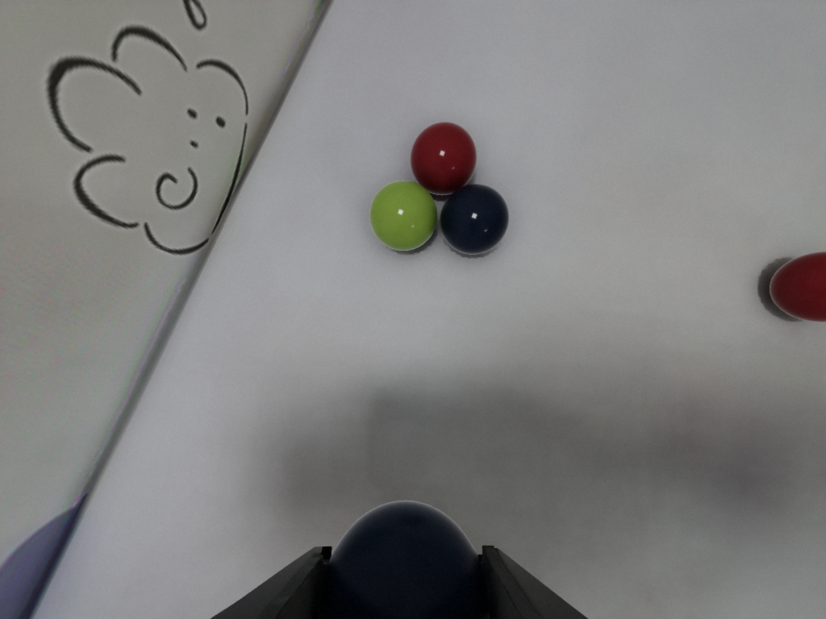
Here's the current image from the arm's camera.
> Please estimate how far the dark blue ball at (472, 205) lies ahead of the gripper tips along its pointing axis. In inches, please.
approx. 3.0 inches
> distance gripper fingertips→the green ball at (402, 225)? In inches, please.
approx. 5.1 inches
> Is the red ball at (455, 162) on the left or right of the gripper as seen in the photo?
right
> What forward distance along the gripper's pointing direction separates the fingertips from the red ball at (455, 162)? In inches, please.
approx. 3.3 inches
